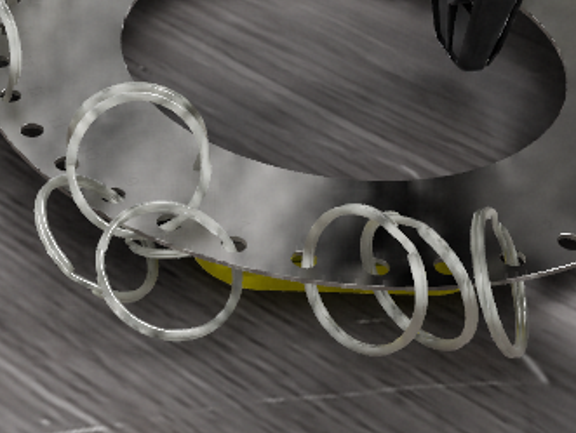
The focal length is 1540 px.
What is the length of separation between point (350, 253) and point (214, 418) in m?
0.04

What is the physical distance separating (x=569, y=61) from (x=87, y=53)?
0.304 ft

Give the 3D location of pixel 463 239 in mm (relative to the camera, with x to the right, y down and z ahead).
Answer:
(29, 4, 254)

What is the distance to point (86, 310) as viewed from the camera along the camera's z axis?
24.3 centimetres

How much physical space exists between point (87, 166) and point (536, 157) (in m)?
0.08

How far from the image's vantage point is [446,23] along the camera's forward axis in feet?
0.99

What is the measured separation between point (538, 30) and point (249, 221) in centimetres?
10.4

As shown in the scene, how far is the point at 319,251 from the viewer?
24.7 cm

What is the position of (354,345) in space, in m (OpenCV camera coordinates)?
(0.010, 0.020, 0.241)

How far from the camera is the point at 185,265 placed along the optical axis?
255 mm

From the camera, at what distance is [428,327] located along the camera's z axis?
24.8 centimetres

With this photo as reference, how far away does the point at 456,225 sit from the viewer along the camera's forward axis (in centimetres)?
25.7

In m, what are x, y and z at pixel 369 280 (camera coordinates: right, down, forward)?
(0.013, 0.010, 0.243)

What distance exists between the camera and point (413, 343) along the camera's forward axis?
0.804 ft

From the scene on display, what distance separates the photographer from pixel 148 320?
0.797 ft

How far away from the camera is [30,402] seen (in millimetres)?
226
